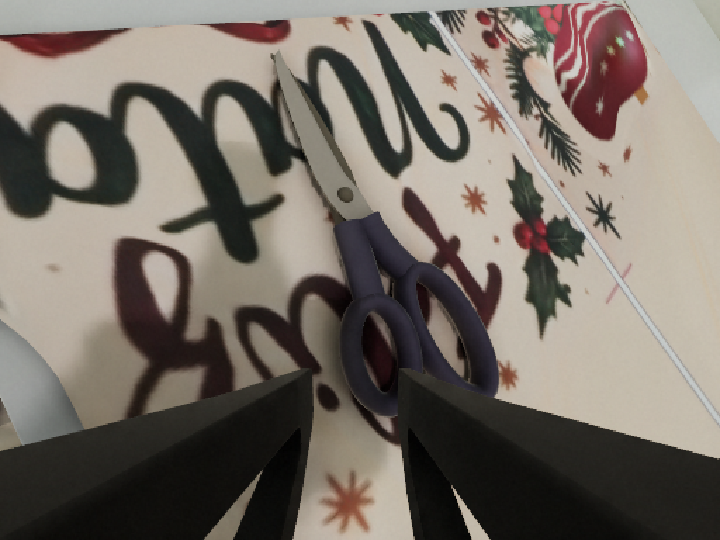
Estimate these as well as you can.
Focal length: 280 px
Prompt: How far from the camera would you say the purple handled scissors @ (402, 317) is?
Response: 0.120 m

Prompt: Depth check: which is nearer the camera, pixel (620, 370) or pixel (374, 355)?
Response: Pixel (374, 355)

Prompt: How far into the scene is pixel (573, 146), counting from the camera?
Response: 0.231 m

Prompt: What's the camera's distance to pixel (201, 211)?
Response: 0.119 m

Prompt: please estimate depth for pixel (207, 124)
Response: 0.129 m

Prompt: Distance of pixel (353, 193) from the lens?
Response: 0.134 m

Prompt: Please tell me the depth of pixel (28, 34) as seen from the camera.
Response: 0.113 m

